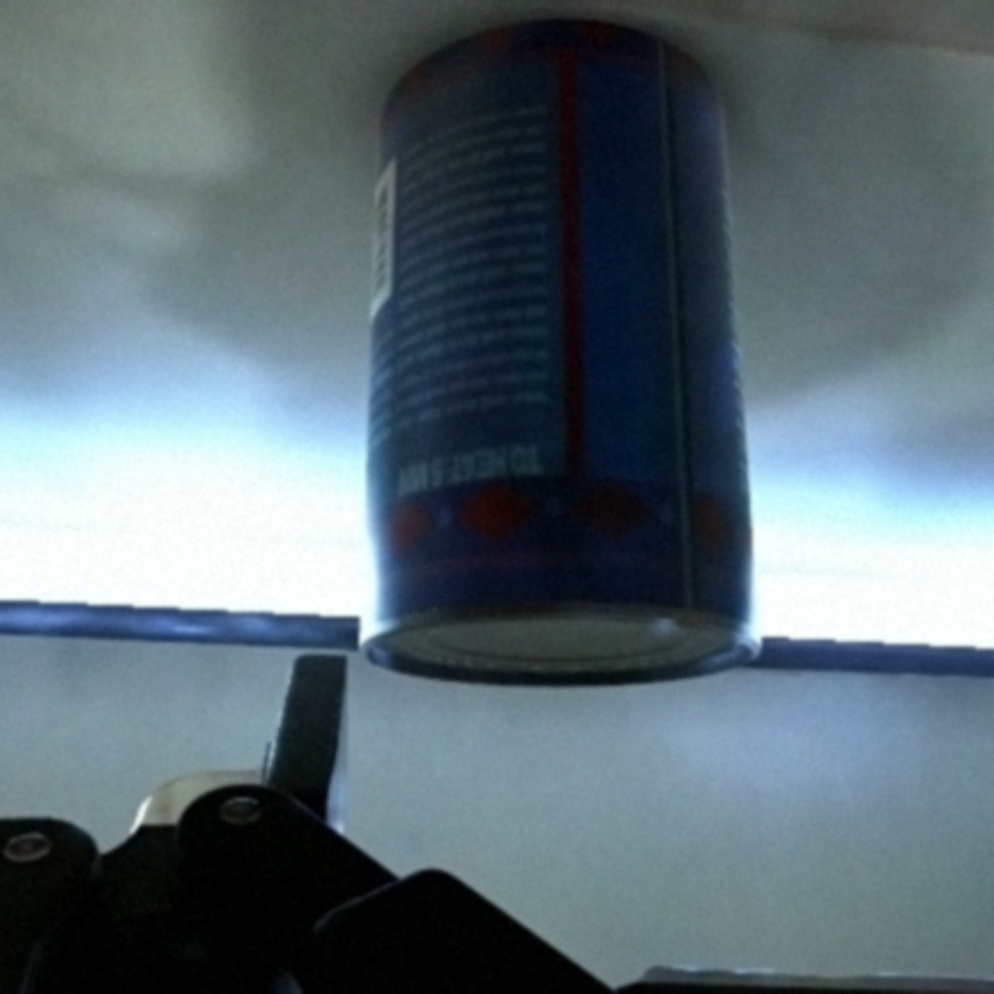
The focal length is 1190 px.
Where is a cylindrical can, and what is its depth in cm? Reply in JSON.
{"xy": [514, 150], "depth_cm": 21.3}
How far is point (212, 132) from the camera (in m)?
0.259
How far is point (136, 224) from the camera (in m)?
0.296
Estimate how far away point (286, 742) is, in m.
0.128
